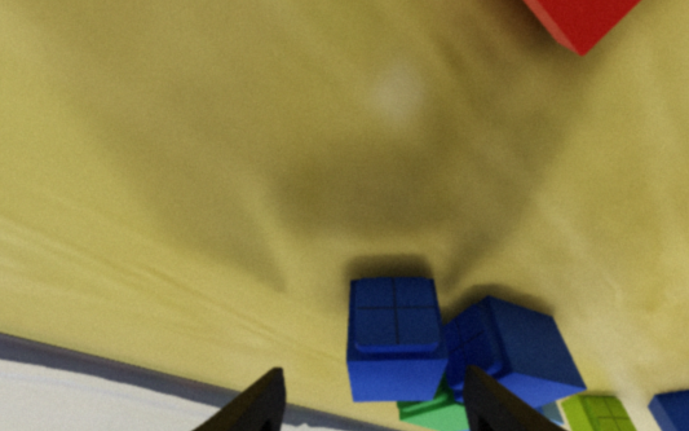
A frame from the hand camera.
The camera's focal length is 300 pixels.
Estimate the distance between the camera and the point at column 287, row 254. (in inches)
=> about 4.1 inches
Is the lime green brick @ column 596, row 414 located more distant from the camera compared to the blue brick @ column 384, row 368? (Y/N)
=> Y
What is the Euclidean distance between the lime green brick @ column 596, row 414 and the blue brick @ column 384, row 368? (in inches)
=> about 7.6 inches
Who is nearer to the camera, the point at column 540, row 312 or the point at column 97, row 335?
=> the point at column 540, row 312
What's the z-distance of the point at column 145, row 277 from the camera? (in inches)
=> about 4.6 inches
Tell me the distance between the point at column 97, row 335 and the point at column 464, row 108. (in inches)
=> about 7.2 inches
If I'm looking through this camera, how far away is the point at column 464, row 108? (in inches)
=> about 2.7 inches
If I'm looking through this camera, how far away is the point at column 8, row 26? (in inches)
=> about 2.7 inches
